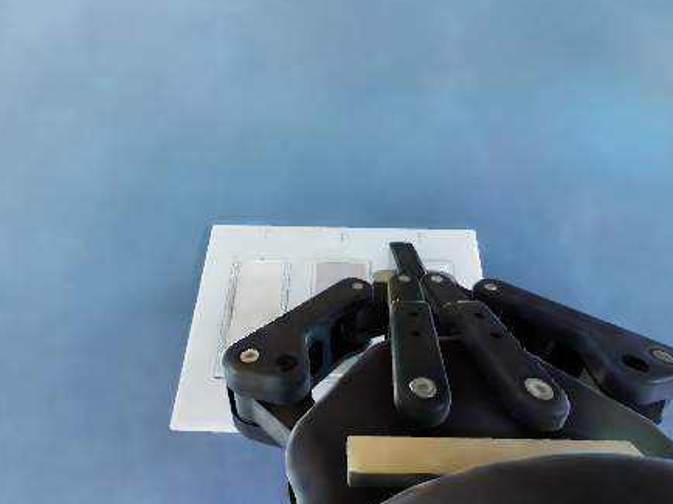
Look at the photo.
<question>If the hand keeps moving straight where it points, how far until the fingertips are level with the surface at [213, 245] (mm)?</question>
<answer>24 millimetres</answer>
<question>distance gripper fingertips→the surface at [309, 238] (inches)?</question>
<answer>2.2 inches</answer>
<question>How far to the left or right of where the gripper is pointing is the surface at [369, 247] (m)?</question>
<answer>Left by 0.013 metres</answer>
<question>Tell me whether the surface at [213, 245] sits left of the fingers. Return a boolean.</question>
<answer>True</answer>
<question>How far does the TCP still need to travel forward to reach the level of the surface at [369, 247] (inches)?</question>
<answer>0.9 inches</answer>
